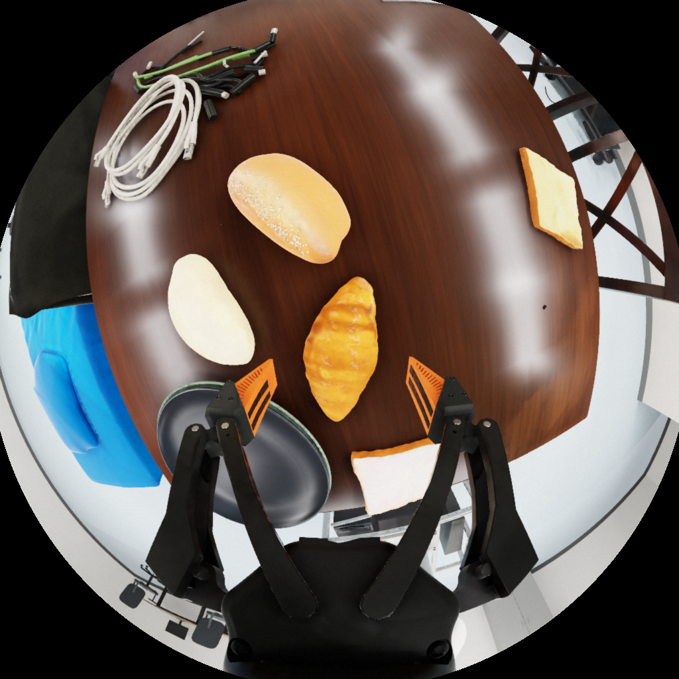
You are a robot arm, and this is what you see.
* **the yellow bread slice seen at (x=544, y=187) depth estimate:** 18.6 cm
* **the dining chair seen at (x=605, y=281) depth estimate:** 32.0 cm
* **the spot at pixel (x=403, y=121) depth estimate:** 19.1 cm
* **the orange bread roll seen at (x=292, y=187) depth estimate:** 15.5 cm
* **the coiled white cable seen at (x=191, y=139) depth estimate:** 18.4 cm
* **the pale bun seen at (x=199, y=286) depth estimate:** 18.8 cm
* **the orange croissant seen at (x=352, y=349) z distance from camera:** 20.0 cm
